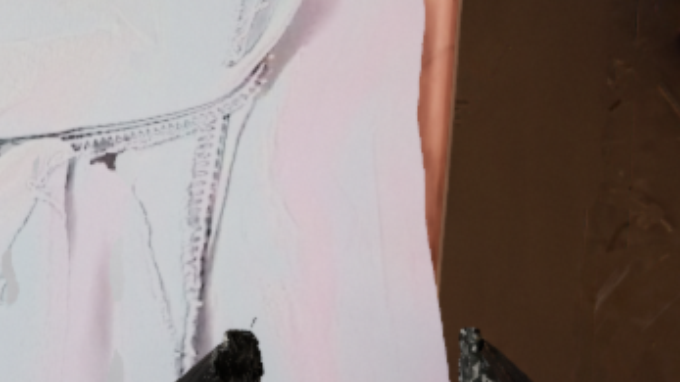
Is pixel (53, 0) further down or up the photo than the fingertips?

Pixel (53, 0) is further up in the photo.

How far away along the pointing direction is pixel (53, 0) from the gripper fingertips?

0.130 m along the approach axis.

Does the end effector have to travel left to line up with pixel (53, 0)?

Yes.

